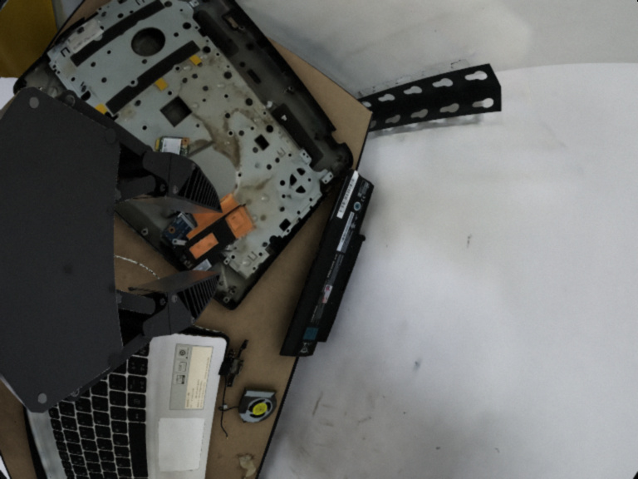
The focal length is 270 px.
Where along the depth axis is the heatsink plate at 213,232, counting from the camera?
about 217 millimeters
closer to camera: the spot at 289,168 or the small blue circuit board at 184,229?
the small blue circuit board at 184,229
Give me the range from the camera to the spot at 31,305.
about 38 millimeters
which is deeper the grey cooling fan at 256,407 or the spot at 373,178
the spot at 373,178
I'd like the distance from the camera to the black laptop battery at 331,281.
about 287 millimeters
If I'm looking through this camera, how far away is the spot at 85,87?
about 132 millimeters
Could you check which is nearer to the camera, the spot at 342,394 or the spot at 165,393?
the spot at 165,393
